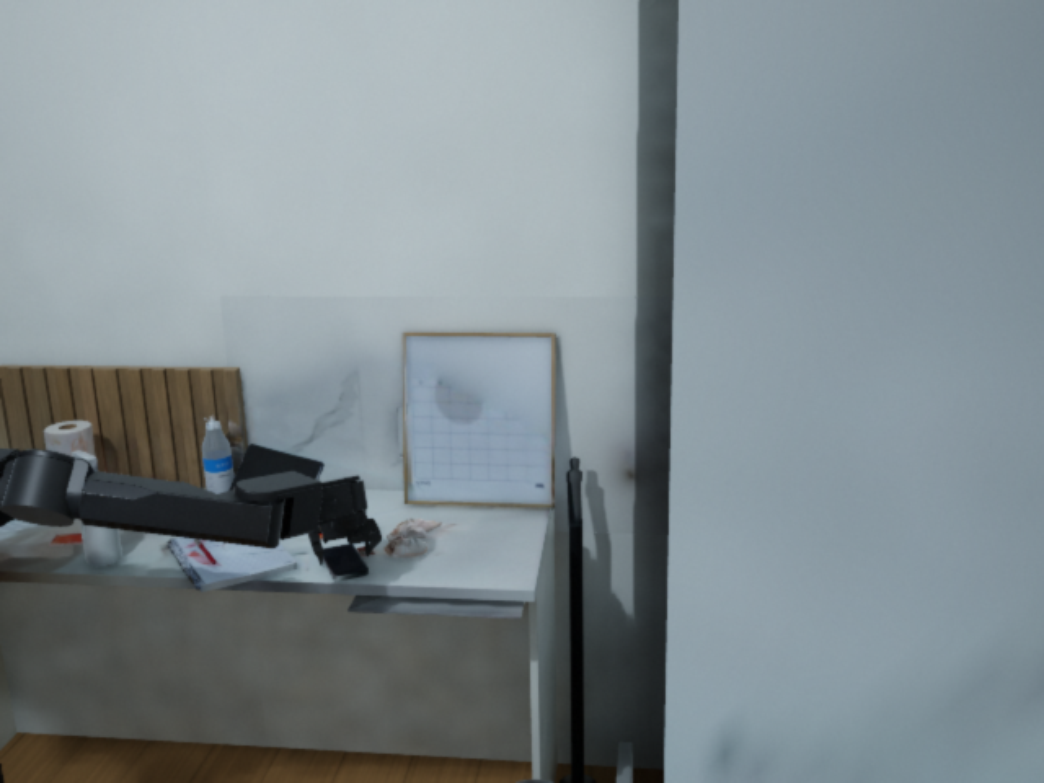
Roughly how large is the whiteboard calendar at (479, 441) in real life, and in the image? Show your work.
Actual size: about 41.9 cm
Endpoints: (479, 332), (479, 505)
Size in pixels = 505 - 332 = 173 px
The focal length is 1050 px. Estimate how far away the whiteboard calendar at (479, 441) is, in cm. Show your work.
Distance from the camera = focal length * actual size / size in pixels = 1050 * 41.9 / 173 = 254.3 cm
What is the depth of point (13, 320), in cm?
266.0
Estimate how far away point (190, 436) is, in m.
2.653
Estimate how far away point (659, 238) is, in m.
2.405
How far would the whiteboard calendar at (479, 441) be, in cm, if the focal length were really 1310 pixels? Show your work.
Distance from the camera = focal length * actual size / size in pixels = 1310 * 41.9 / 173 = 317.3 cm
